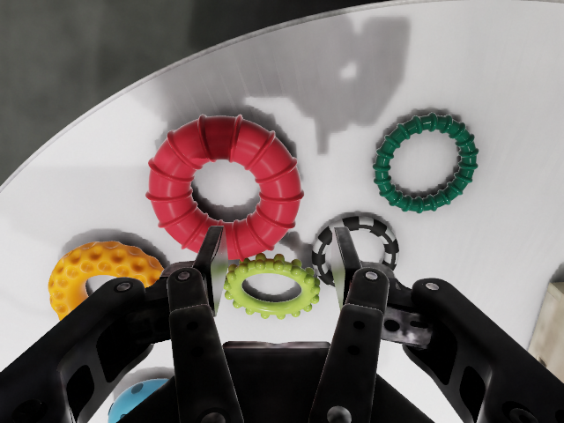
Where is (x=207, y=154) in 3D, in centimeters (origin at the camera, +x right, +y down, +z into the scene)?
(-4.1, -3.2, 19.9)

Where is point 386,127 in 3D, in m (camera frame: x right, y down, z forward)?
(0.064, -0.051, 0.219)

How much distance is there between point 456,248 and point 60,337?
243 millimetres

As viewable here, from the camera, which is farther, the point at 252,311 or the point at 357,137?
the point at 252,311

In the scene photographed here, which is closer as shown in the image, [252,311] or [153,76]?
[153,76]

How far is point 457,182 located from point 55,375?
22.2 cm

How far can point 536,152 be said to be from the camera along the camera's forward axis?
0.226 metres

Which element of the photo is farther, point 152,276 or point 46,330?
point 46,330

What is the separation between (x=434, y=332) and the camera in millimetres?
117

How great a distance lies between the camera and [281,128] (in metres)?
0.220

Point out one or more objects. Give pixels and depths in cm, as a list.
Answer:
- dark green ring (419,205): 22.9 cm
- red ring (195,225): 22.3 cm

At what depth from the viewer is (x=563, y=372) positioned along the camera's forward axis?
0.256 m

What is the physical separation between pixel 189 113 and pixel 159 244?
96 millimetres

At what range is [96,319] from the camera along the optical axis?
10.3 cm

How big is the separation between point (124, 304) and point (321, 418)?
0.228 feet

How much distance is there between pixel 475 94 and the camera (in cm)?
21.1

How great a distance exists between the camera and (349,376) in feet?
0.262

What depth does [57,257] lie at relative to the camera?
26.0cm
